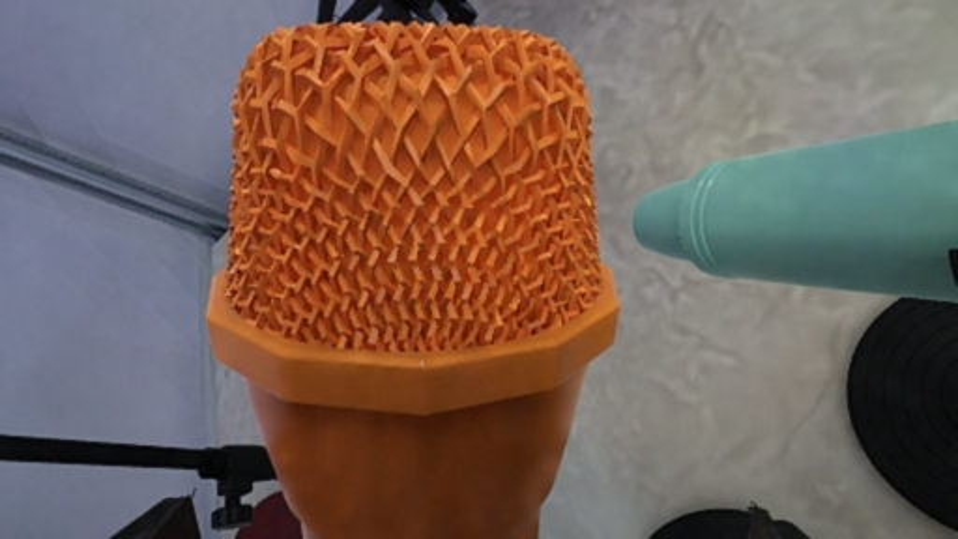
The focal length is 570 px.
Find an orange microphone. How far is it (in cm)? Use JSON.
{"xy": [451, 223], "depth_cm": 5.0}
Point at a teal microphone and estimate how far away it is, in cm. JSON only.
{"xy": [781, 201], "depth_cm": 11.2}
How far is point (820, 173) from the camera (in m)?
0.106
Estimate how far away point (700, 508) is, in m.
0.304
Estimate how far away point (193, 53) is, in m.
0.627
